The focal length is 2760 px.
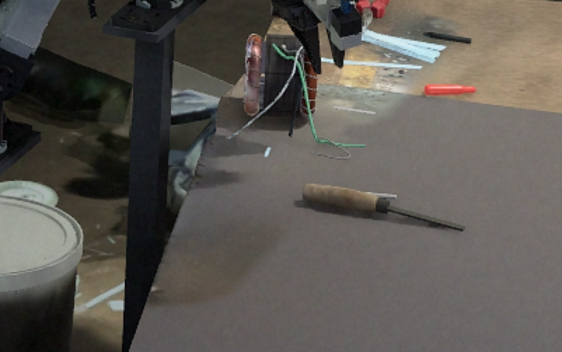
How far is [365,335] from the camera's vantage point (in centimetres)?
304.4

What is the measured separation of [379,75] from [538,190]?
0.424m

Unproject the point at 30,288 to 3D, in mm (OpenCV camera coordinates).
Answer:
(-342, 153, 3781)

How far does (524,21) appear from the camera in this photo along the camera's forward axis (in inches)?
159.48

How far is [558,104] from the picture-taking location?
374.5 cm

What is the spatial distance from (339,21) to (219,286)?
1.359ft

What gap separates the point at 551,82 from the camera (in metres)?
3.823

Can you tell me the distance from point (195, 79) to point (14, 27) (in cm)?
182.7

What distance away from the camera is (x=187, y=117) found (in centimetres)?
495.1

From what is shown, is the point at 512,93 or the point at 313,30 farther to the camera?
the point at 512,93

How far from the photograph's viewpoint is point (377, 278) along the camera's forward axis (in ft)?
10.452

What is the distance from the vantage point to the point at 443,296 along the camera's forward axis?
10.338ft

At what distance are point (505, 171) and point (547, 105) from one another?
0.257 meters

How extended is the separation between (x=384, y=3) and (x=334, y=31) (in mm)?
681

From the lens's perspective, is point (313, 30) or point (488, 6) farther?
point (488, 6)

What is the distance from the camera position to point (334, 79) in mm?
3779

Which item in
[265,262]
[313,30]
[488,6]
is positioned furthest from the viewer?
[488,6]

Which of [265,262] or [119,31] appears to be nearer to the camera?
[265,262]

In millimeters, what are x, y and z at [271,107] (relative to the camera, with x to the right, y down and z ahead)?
(-13, -89, 3586)

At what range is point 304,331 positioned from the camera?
3.045 meters

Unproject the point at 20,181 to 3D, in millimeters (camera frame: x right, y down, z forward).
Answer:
(-469, 10, 4987)

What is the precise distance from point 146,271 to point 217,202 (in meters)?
0.786

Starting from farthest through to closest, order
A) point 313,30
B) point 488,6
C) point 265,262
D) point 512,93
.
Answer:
point 488,6 > point 512,93 > point 313,30 > point 265,262
